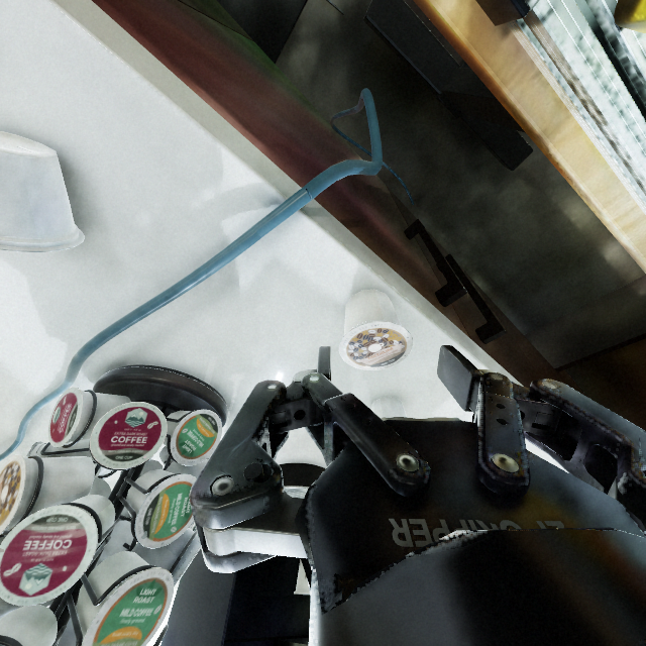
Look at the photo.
I'd like the distance from the camera to the spot at (559, 313). I need it in cm. Use a full sentence. Answer: Looking through the camera, the spot at (559, 313) is about 133.6 centimetres away.
the depth at the blue cable seen at (154, 302) in cm? Use a full sentence. Answer: Seen from the camera, the blue cable seen at (154, 302) lies at a depth of 17.3 centimetres.
Depth to the white coffee pod seen at (370, 333), please. I need it in cm. Use a full sentence. Answer: The white coffee pod seen at (370, 333) is at a depth of 16.8 centimetres.
